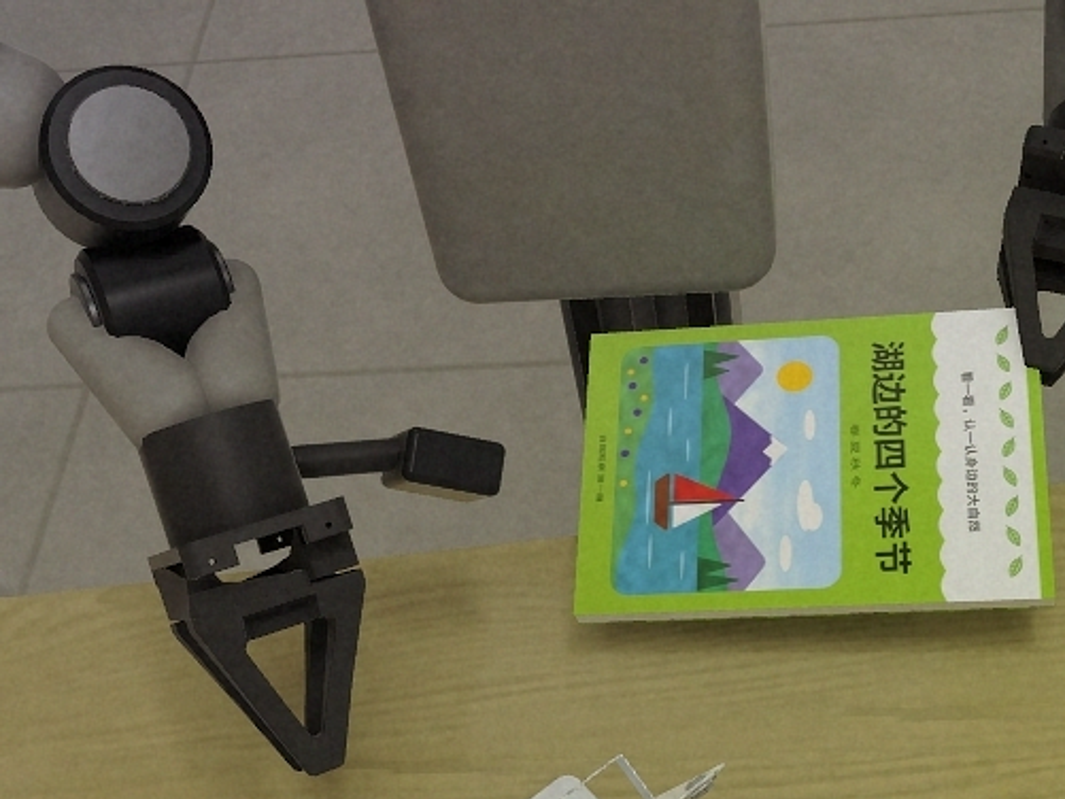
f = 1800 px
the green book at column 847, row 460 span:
213 mm
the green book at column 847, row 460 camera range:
822 mm
